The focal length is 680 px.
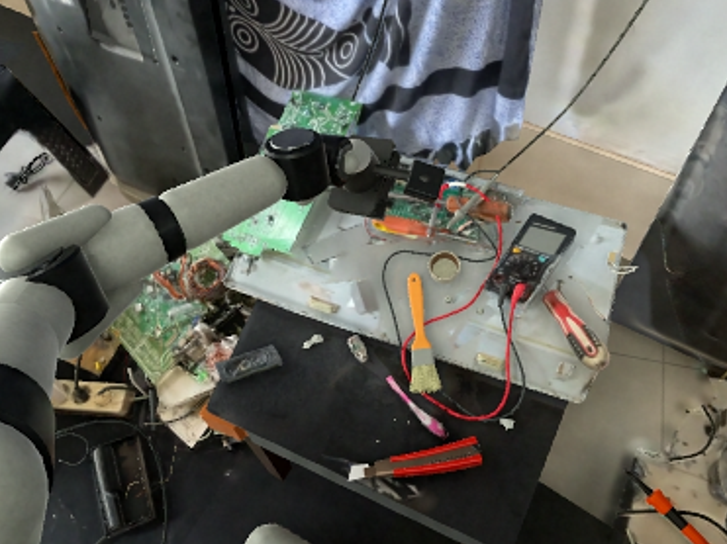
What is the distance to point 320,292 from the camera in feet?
3.34

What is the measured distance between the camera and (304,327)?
1023 millimetres

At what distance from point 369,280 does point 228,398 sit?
0.872ft

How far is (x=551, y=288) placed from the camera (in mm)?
978

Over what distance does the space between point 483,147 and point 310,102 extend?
29.2cm

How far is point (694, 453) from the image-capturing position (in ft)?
4.26

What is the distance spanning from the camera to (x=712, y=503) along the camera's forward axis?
125.0cm

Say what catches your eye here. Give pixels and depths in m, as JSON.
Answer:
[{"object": "orange soldering iron", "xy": [690, 533], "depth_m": 1.199}, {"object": "black multimeter", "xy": [504, 286], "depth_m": 0.930}, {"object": "dark grey oblong block", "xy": [249, 362], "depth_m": 0.971}]

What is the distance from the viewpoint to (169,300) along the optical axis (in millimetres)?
1326

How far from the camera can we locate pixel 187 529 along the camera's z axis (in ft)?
4.16

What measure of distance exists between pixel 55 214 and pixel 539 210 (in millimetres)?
1104

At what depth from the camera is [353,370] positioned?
3.226ft

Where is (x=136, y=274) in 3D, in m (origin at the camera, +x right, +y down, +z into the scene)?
(-0.209, 0.003, 0.622)

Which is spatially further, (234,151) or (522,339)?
(234,151)

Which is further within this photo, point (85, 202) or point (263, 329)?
point (85, 202)

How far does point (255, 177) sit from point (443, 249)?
42.1 centimetres

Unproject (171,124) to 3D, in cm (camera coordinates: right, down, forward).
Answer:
(-37.1, -28.5, 130.6)
